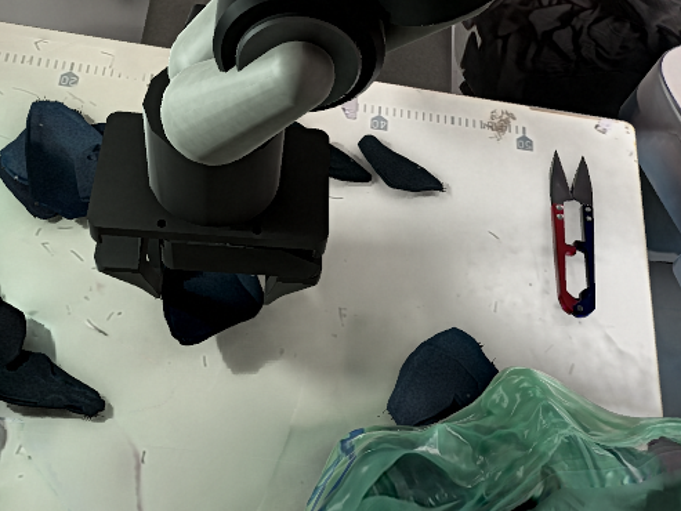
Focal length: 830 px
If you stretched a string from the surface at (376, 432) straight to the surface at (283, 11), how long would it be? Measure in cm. about 22.9cm
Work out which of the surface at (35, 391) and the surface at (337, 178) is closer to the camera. the surface at (35, 391)
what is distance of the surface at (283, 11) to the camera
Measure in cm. about 26.1cm
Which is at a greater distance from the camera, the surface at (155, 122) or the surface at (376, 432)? the surface at (376, 432)
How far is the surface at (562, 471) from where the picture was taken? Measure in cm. about 39.0cm
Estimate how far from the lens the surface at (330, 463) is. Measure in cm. about 42.9cm
